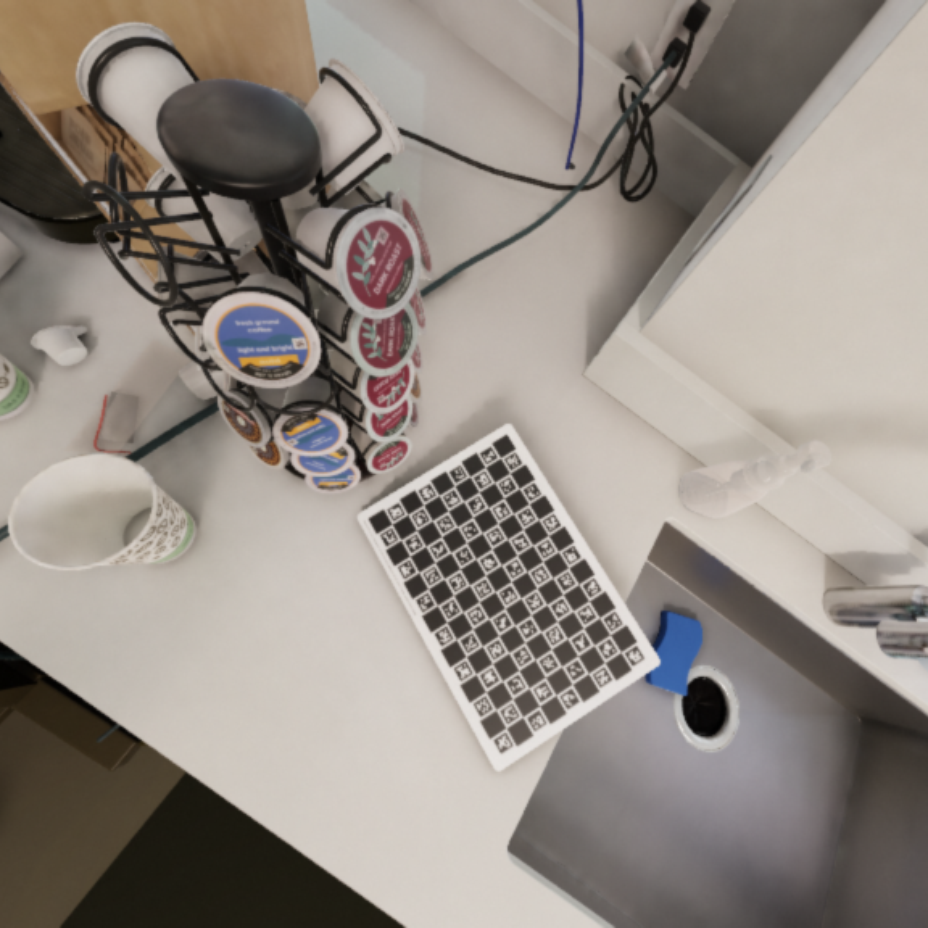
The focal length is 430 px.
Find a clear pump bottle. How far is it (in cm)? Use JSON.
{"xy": [740, 482], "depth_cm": 50.3}
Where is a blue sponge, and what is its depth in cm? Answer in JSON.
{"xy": [672, 674], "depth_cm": 66.8}
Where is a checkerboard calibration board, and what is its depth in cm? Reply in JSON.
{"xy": [461, 553], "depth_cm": 46.3}
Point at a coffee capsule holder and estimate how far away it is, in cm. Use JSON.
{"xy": [240, 116], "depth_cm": 19.1}
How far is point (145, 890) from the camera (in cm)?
95.2
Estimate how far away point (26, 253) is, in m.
0.48
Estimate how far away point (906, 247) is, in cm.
32.5
